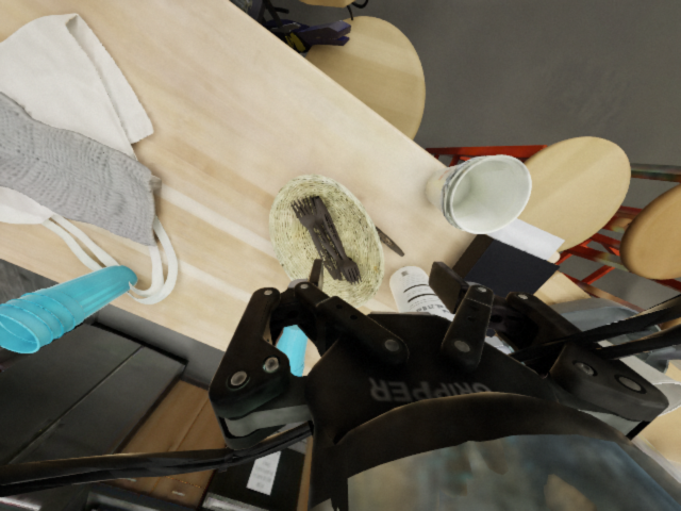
Input: Between the white tote bag at (51, 63) and the gray cloth at (65, 175), which is further from where the shot was taken?
Output: gray cloth
Input: Which is further off, the paper cup at (503, 185) or the blue cup at (55, 328)?
Output: blue cup
Input: which is deeper the point at (558, 371) or the blue cups at (57, 292)
Output: blue cups at (57, 292)
Input: Who's farther from the camera here, the point at (446, 395) or the point at (570, 22)?
Output: point at (570, 22)
Input: Give me the depth of the point at (336, 211). Give it in inches.
Output: 13.0
